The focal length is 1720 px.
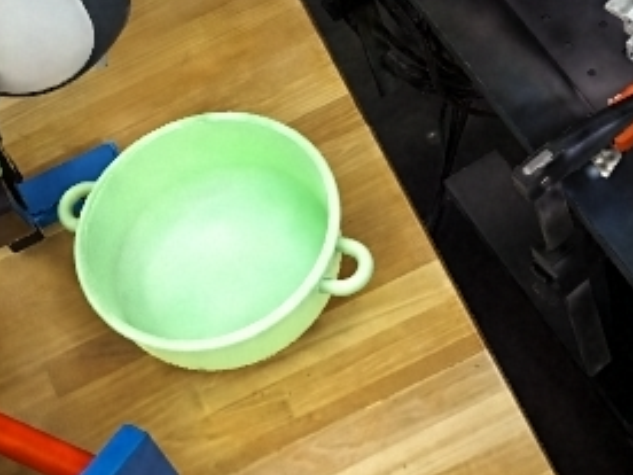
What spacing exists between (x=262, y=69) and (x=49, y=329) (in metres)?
0.214

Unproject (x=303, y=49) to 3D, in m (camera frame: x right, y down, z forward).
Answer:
(-0.008, -0.121, 1.101)

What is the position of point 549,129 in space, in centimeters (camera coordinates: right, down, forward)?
(14.0, -6.5, 103.1)

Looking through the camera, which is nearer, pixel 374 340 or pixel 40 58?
pixel 40 58

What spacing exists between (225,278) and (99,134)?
0.146 meters

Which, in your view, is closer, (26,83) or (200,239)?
(26,83)

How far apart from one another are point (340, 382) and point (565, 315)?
2.542 ft

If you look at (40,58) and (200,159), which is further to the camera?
(200,159)

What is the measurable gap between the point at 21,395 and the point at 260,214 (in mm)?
177

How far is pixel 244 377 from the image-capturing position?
993mm

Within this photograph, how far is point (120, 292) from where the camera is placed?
1030 mm

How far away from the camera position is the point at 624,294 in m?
1.425

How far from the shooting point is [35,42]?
76.3 cm

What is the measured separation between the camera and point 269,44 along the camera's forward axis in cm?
110.9

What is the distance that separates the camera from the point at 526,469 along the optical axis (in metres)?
0.929

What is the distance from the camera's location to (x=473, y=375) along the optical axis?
0.963m

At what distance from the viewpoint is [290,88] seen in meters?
1.088
